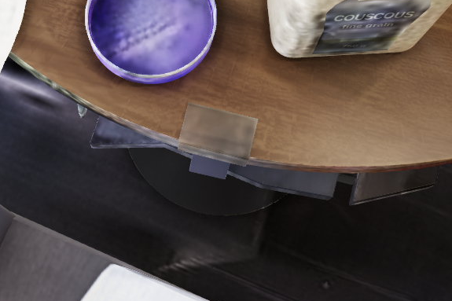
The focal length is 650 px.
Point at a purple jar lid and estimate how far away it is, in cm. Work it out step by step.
Position in the image: (127, 22)
Endpoints: (85, 20), (216, 20)
Size in pixels = 216 - 85 = 131 px
Real size ≈ 9.3 cm
Distance from the camera = focal length * real size / size in pixels = 650 * 9.3 / 131 = 46.1 cm
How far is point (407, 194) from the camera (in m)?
1.530
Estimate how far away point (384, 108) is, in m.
0.454
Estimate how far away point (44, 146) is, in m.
1.573
